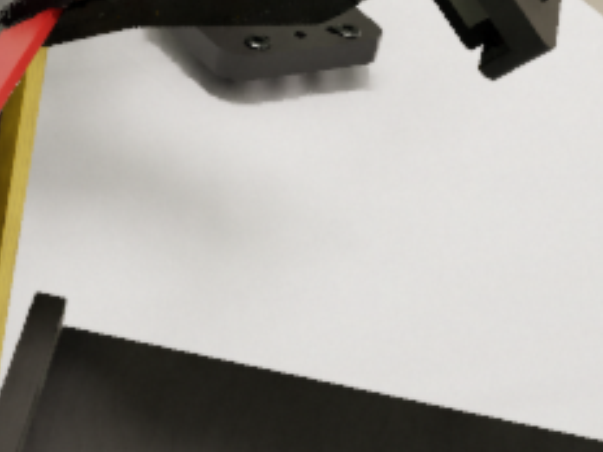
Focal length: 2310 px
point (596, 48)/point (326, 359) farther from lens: point (596, 48)
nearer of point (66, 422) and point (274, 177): point (66, 422)
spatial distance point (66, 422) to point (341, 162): 33.8 centimetres
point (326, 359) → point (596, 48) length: 26.9 centimetres
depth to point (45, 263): 70.2 centimetres
